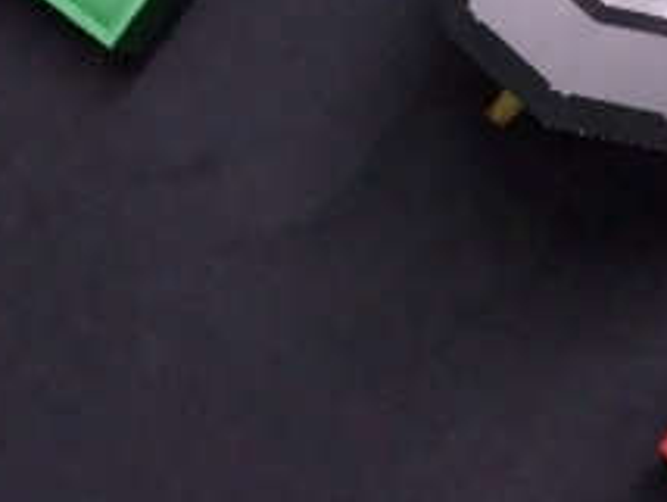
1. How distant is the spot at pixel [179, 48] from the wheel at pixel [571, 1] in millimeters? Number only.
174
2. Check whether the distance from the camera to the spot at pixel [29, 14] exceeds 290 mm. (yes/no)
yes
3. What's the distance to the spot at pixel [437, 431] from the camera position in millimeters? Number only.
452
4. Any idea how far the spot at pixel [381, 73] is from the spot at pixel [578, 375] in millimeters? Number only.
114
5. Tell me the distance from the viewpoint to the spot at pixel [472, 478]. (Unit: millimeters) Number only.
451
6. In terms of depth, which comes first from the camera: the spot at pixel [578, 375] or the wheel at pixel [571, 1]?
wheel at pixel [571, 1]
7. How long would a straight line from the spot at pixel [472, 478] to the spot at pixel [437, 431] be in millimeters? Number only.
18
